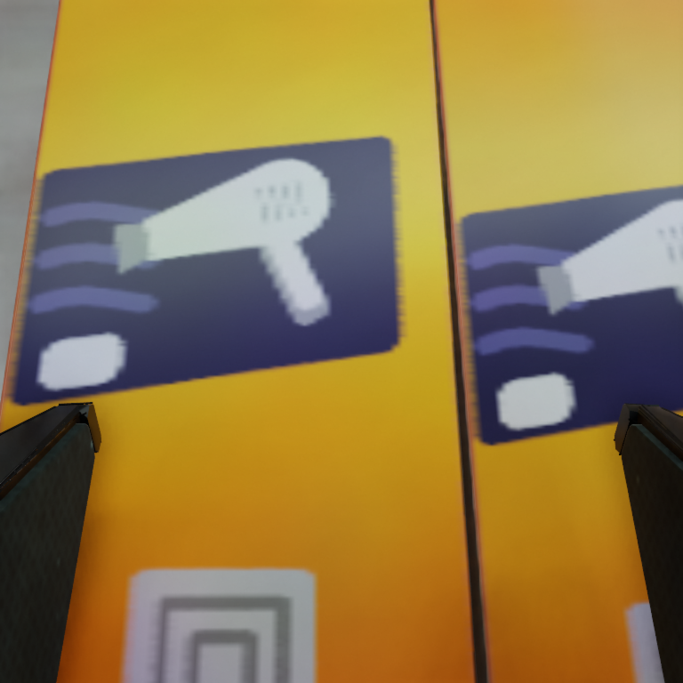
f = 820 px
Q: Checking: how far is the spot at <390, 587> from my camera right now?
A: about 92 mm
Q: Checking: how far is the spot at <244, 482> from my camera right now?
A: about 95 mm
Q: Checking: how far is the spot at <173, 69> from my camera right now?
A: about 115 mm
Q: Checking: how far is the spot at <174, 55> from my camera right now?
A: about 116 mm
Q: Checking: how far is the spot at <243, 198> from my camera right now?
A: about 108 mm
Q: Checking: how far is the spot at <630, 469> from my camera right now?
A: about 81 mm
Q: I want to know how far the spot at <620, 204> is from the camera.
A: about 114 mm
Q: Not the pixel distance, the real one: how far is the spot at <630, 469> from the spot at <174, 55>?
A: about 82 mm
